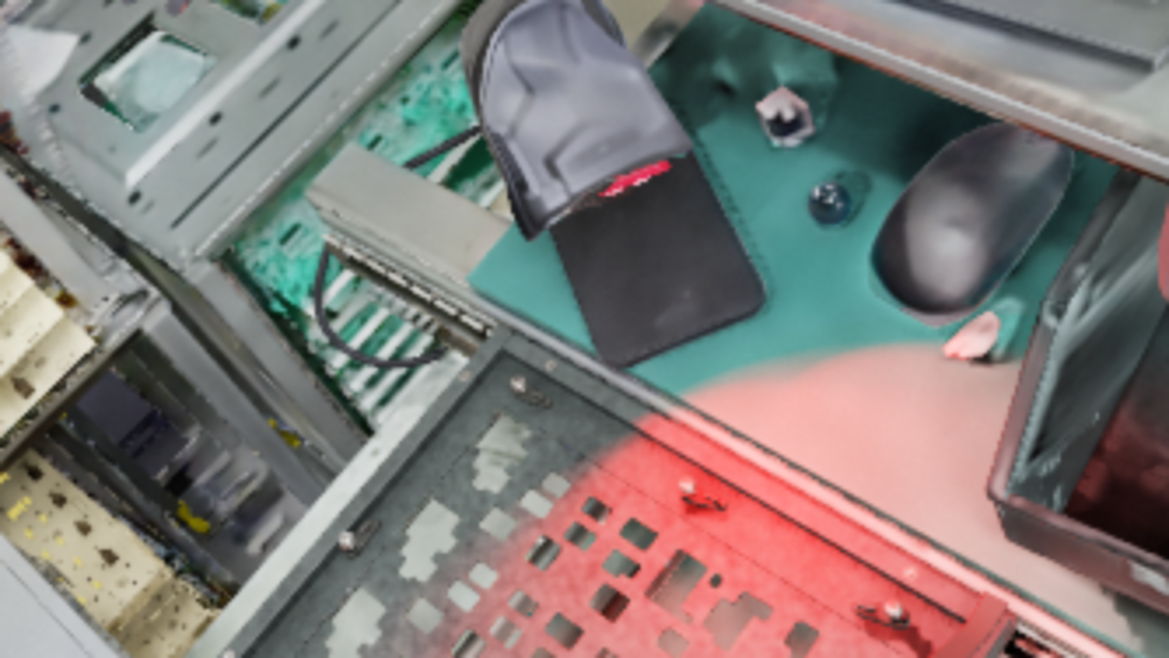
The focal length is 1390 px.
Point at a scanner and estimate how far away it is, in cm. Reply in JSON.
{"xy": [600, 127], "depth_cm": 52.1}
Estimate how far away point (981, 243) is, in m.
0.58
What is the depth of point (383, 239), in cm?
76.1
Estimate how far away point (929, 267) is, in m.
0.58
